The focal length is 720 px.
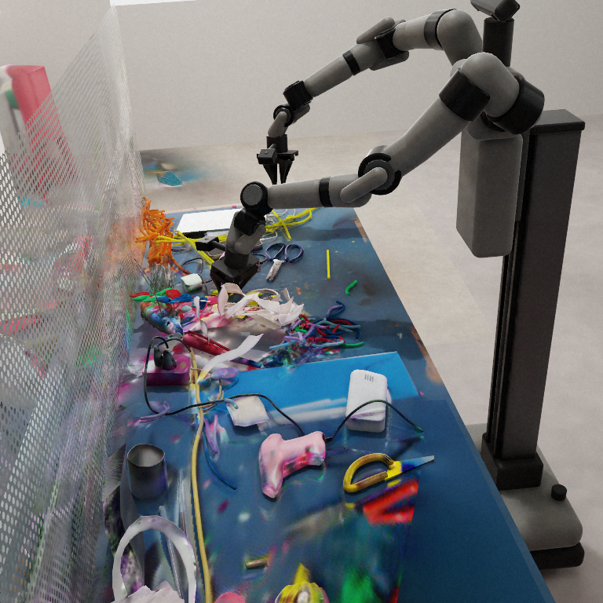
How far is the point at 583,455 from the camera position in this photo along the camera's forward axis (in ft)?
7.786

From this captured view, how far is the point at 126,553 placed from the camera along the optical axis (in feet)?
3.094

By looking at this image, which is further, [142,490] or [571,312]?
[571,312]

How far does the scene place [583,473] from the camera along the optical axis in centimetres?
230.2

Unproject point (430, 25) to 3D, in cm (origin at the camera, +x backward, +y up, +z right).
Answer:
(-160.7, 62.0, 29.0)

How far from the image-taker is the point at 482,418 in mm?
2566

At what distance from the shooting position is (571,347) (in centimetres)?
291.7

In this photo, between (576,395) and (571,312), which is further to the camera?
(571,312)

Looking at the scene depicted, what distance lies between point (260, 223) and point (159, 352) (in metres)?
0.377

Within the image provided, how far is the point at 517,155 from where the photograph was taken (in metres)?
1.506

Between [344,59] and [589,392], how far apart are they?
5.204 feet

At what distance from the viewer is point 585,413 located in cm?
255.8

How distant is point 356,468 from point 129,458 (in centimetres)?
36.7

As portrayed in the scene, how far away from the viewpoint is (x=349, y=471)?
3.776 ft

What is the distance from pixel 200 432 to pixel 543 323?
3.090ft

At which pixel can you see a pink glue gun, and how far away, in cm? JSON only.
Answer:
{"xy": [289, 458], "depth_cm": 117.7}

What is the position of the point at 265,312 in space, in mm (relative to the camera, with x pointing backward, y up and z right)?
(-1561, -23, -78)
